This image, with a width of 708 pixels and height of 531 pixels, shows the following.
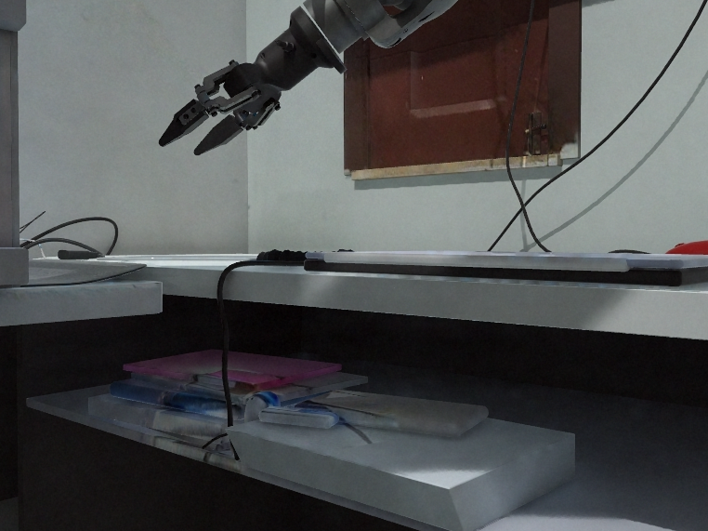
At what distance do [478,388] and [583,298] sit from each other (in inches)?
25.84

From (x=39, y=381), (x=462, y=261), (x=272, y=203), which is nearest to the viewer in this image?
(x=462, y=261)

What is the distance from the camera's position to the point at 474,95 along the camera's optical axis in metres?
1.35

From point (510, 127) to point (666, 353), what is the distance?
406mm

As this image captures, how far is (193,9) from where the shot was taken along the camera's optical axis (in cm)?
160.1

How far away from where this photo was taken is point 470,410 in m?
0.78

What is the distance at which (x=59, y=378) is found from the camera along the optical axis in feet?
3.73

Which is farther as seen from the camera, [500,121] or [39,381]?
[500,121]

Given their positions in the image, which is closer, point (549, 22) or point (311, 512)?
point (549, 22)

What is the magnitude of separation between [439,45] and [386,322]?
51.7cm

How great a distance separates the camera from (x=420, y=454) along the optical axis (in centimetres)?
66.8

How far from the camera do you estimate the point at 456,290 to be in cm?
61.5

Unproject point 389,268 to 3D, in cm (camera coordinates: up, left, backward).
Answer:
(-0.3, -3.3, -69.7)

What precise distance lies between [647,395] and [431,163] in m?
0.56

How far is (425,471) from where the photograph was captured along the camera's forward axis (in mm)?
621

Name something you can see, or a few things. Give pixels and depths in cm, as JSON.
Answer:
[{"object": "magenta notebook", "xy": [272, 375], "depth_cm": 92.2}, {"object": "dark grey desk mat", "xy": [45, 271], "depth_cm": 90.0}, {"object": "blue packet", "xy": [181, 401], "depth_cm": 88.3}, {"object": "flat box", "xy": [439, 481], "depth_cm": 59.5}, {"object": "flat rectangular package", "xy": [431, 411], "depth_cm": 77.1}, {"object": "closed laptop", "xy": [631, 263], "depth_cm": 55.9}]

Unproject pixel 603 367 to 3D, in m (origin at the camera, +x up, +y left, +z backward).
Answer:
(-0.152, -0.370, -1.143)

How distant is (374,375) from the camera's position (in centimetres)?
129.0
